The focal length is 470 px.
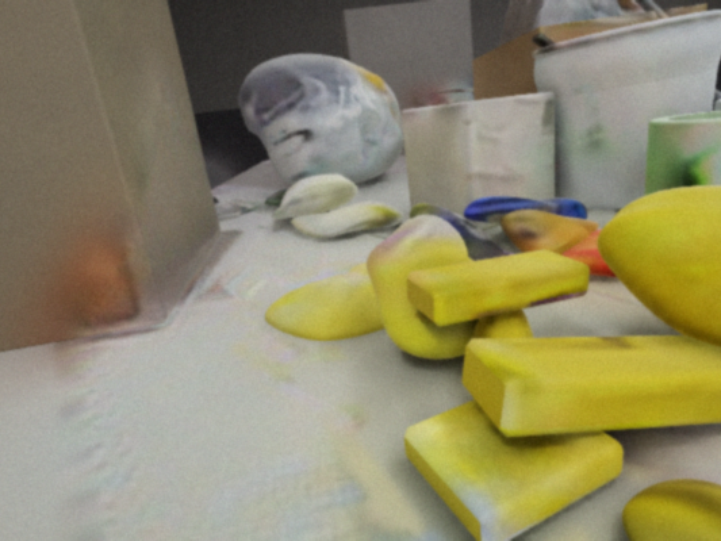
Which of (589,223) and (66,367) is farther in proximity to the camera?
(589,223)

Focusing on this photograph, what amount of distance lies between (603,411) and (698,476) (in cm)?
3.7

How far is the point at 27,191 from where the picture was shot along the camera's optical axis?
0.305m

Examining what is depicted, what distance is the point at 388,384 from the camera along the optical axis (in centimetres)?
22.3

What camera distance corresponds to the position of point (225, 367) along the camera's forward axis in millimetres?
264

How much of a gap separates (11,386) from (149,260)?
4.13 inches

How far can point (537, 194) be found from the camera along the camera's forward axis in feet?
1.618

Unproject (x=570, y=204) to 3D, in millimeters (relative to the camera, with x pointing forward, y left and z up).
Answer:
(403, -186, 58)

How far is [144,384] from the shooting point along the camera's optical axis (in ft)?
0.848

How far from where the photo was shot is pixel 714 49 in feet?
1.356

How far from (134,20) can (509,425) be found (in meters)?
0.428

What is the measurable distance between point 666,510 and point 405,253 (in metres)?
0.144

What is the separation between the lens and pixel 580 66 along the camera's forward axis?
437 mm

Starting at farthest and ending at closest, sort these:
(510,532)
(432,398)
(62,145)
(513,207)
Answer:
(513,207)
(62,145)
(432,398)
(510,532)

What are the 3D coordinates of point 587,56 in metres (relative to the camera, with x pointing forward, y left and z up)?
(0.430, -0.215, 0.203)

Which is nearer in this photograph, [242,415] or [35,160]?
[242,415]

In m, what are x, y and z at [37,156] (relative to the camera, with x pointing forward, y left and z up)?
(0.300, 0.199, 0.071)

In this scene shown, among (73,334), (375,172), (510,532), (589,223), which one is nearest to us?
(510,532)

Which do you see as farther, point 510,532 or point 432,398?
point 432,398

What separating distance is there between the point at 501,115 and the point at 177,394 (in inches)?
14.62

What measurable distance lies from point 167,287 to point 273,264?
114 mm

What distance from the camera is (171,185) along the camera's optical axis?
0.419 m

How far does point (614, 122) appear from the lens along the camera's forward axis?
44.1 cm
